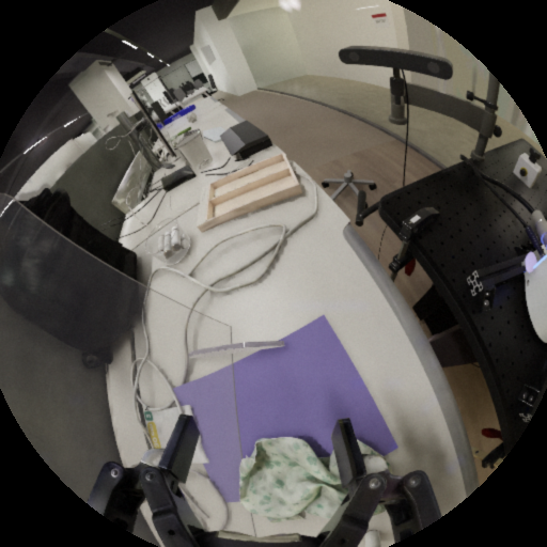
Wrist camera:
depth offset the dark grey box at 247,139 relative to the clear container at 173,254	15.5 cm
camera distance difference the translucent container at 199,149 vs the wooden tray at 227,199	10.3 cm
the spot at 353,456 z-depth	6.2 cm
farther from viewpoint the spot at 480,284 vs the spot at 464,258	the spot at 464,258
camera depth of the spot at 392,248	107.6 cm
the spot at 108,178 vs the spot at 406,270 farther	the spot at 108,178
